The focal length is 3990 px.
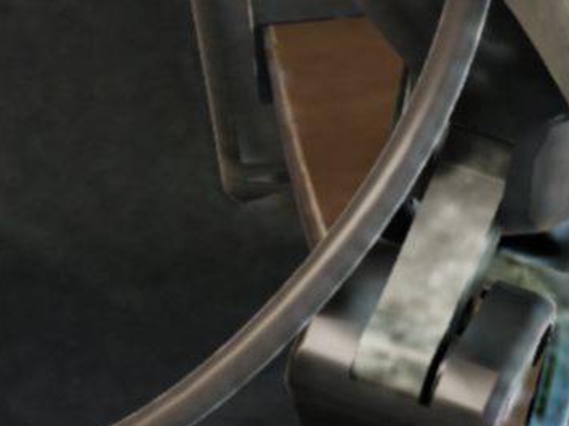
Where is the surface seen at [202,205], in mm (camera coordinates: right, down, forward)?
(-38, -3, 1856)

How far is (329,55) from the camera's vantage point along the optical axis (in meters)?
0.696

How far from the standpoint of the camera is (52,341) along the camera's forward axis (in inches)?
71.84

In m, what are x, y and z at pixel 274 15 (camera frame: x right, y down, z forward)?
(-0.002, -0.035, 0.699)

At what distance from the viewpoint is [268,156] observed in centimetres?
181.4

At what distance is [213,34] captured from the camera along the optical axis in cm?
172.4

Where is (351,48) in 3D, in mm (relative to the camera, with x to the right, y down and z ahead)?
(12, -29, 696)

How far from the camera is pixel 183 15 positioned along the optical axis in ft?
6.255

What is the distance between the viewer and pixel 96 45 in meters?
1.900

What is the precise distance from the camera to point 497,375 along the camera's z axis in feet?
1.571

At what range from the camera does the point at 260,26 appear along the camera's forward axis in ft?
2.294

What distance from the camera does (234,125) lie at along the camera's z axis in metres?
1.791
